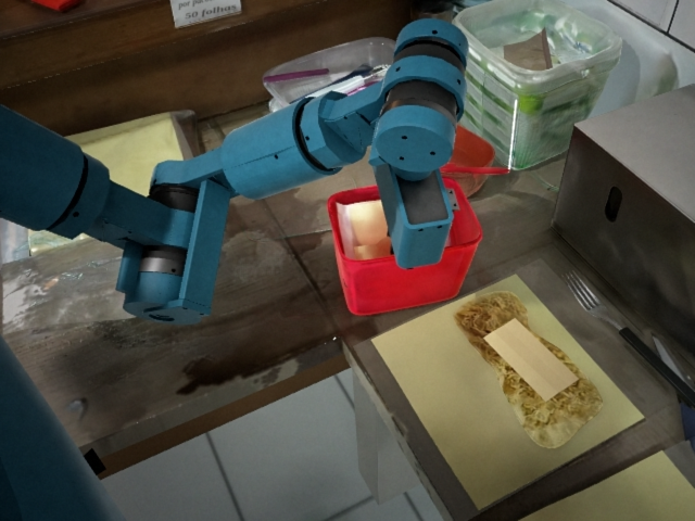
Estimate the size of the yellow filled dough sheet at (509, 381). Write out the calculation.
True size ≈ 23.0 cm
Endpoints: (459, 299), (561, 465)
Apparent size = √((561 − 459)² + (465 − 299)²) = 195 px
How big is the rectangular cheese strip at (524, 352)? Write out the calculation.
True size ≈ 10.0 cm
Endpoints: (500, 327), (562, 390)
Apparent size = √((562 − 500)² + (390 − 327)²) = 88 px
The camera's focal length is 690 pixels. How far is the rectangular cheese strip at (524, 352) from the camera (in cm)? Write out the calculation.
Depth = focal length × true size / apparent size = 690 × 10.0 / 88 = 78.4 cm
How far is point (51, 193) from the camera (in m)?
0.540
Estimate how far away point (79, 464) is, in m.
0.144
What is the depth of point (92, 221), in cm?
57.6
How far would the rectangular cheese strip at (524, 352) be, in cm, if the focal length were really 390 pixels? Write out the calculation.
Depth = focal length × true size / apparent size = 390 × 10.0 / 88 = 44.3 cm
